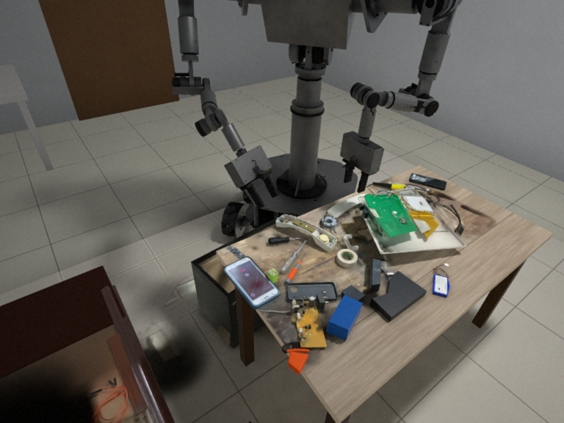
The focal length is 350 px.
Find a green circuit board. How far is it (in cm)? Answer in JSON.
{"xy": [402, 222], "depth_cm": 105.4}
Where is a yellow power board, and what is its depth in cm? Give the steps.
Position in the image: (313, 334)
Opposite edges: (301, 301), (312, 347)
Apparent span = √((312 − 301)² + (347 − 301)²) = 47 px
Actual span ≈ 12.0 cm
Distance = focal length × actual span / apparent span = 350 × 12.0 / 47 = 89.4 cm
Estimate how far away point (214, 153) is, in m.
2.611
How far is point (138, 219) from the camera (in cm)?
198.2
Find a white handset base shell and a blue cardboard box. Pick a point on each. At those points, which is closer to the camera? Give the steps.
White handset base shell: pixel (297, 223), depth ≈ 112.6 cm
Blue cardboard box: pixel (344, 311), depth ≈ 85.8 cm
Comparison: 85.8 < 112.6
Answer: blue cardboard box
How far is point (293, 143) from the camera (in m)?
1.560
